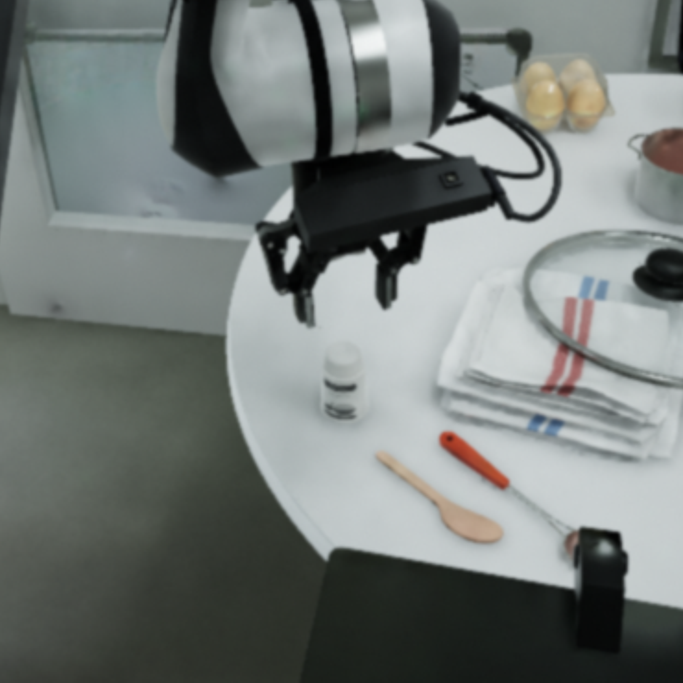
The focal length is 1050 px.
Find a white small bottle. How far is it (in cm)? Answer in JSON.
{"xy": [344, 407], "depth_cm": 92.0}
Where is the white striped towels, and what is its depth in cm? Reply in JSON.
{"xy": [575, 392], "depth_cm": 87.5}
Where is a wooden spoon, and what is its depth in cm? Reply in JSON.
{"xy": [458, 521], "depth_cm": 83.0}
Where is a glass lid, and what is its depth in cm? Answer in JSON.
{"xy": [645, 307], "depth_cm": 93.5}
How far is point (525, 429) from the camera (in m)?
0.89
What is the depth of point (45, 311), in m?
2.18
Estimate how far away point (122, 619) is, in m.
1.62
